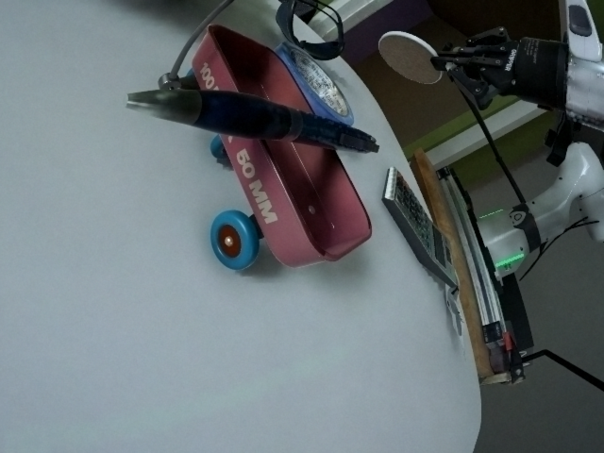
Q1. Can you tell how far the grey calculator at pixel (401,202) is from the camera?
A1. I'd say 281 millimeters.

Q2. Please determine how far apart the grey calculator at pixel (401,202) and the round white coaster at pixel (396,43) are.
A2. I'd say 228 millimeters.

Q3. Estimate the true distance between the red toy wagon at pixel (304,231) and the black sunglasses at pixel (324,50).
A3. It's about 373 millimeters.

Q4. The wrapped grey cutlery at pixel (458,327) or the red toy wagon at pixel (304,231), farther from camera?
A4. The wrapped grey cutlery is further away.

